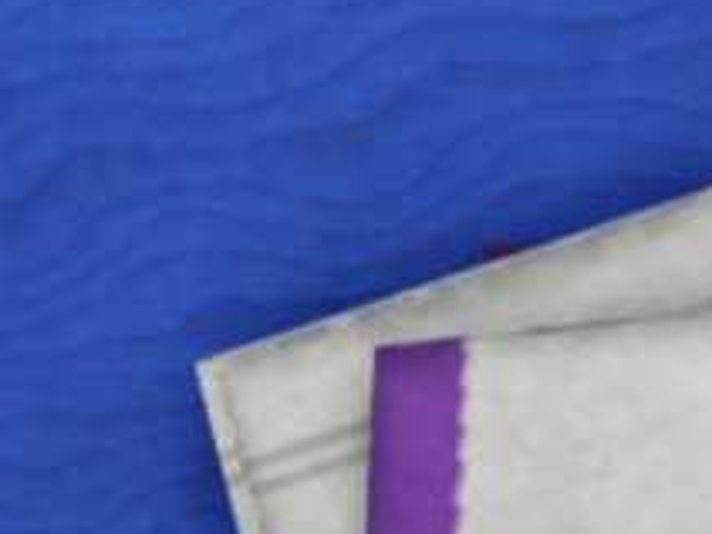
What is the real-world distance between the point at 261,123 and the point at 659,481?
0.090 meters

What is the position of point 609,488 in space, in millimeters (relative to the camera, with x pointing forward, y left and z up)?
(196, -33, -29)

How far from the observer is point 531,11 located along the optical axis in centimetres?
23.0

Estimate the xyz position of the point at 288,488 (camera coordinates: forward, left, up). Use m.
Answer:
(0.218, 0.010, -0.032)

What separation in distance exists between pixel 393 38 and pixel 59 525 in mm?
99

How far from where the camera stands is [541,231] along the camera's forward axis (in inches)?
8.99

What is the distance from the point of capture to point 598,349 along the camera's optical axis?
19.8 centimetres

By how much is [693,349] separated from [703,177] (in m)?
0.036

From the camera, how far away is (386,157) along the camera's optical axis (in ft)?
0.779

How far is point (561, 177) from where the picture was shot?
8.95 inches

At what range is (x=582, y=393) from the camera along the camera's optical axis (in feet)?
0.652

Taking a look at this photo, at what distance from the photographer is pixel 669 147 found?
22.2 cm

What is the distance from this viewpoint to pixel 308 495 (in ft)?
0.712

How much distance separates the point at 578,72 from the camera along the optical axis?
227 mm

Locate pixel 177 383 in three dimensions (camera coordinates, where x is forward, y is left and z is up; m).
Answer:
(0.250, 0.029, -0.019)
